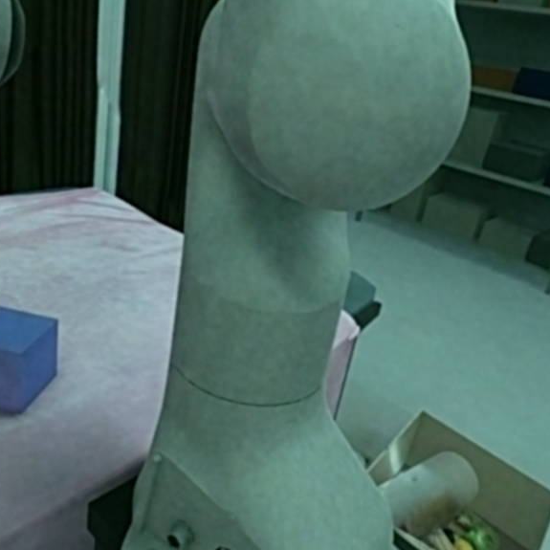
Operator: How much depth separates point (177, 238) from point (77, 47)? Use cm. Just the number.
Robot: 19.0
Operator: How much depth separates the blue-purple cube at pixel (18, 355) from point (187, 110)? Use cm. Just the number.
Robot: 101.7
Operator: How much depth separates point (231, 99) from point (165, 87)? Use cm. Just the number.
Robot: 118.9
Operator: How much depth separates point (282, 78) from point (195, 533)? Use cm. Just the number.
Robot: 16.9
Operator: Compute the norm of the vector from the blue-purple cube at pixel (18, 355) to point (231, 99). Use cm. Just the number.
Robot: 37.3
